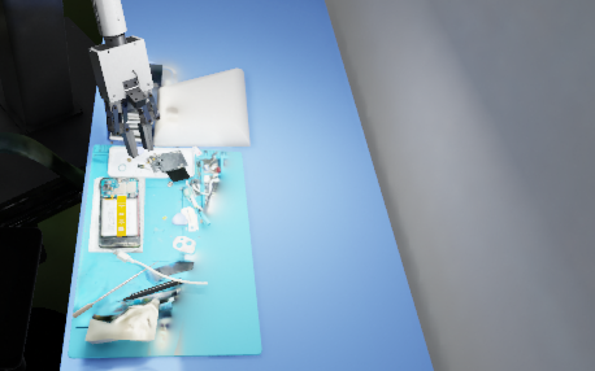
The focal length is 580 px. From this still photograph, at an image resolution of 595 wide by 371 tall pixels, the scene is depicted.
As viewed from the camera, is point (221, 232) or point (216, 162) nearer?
point (221, 232)

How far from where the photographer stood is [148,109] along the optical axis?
112.1 cm

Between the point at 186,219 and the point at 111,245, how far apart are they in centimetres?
14.4

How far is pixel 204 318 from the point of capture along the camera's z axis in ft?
3.15

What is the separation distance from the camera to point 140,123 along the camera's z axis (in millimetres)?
1108

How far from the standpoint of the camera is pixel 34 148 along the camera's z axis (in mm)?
1300

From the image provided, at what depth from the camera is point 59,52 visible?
144.9cm

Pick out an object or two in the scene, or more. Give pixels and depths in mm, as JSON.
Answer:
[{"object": "white rectangular tray", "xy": [117, 158], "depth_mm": 1141}, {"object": "black phone midframe plate", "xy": [170, 160], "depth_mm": 1156}, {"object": "opened phone", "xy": [122, 196], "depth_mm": 1073}, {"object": "beige rag", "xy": [130, 326], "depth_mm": 889}, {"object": "white box", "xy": [192, 103], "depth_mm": 1236}, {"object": "blue repair mat", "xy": [221, 257], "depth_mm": 1045}]

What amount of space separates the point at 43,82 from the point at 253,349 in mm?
951

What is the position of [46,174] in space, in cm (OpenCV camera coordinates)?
(-64.4, -2.8, 146.5)

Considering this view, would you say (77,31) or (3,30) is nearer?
(3,30)

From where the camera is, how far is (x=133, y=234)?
3.363 feet

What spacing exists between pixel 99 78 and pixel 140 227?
0.902 feet

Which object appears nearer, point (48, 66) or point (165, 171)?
point (165, 171)

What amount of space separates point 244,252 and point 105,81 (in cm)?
39.1

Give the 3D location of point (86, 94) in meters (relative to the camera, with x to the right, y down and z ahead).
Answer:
(-0.621, -0.268, 1.682)

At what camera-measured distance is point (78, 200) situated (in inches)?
62.48

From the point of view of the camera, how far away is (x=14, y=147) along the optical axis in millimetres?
1269
